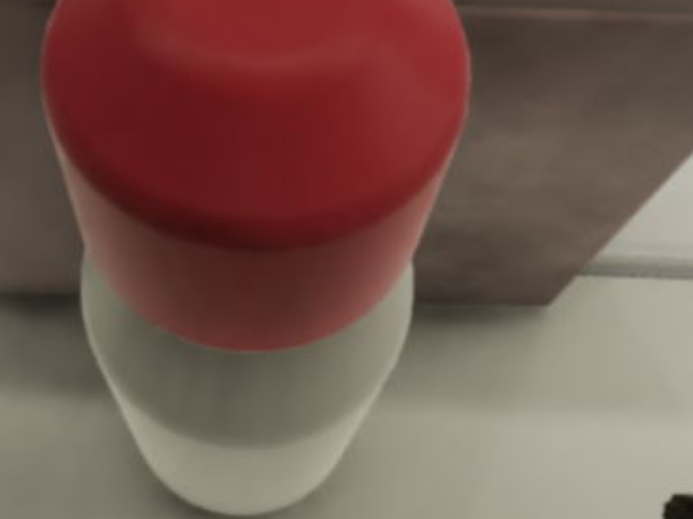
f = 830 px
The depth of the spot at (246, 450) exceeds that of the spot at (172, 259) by 5.4 cm.
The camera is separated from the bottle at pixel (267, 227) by 7.9 cm.
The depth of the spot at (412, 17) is 8.4 cm.
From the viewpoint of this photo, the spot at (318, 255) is 8.5 cm away.
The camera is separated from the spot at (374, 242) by 8.9 cm.
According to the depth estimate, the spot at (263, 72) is 7.6 cm from the camera.
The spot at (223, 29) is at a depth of 7.7 cm.
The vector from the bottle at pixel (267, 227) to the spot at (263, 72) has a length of 1.5 cm.
